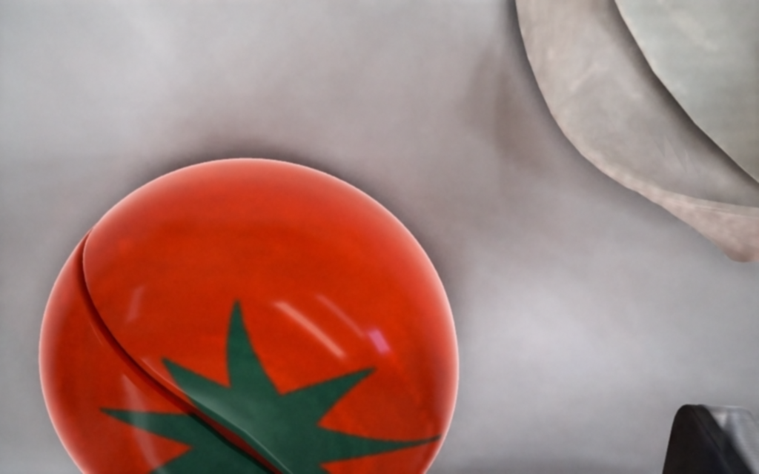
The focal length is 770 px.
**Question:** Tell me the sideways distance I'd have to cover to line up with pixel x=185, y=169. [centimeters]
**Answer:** Best guess: 2.1 centimeters left.

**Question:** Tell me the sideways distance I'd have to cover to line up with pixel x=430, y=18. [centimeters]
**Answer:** Best guess: 1.4 centimeters right.

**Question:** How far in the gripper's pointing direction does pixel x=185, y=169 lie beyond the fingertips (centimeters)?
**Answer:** Close to 2.2 centimeters.

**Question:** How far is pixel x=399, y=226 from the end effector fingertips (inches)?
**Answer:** Looks like 1.1 inches.

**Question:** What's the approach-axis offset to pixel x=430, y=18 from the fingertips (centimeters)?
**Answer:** 3.9 centimeters or so.

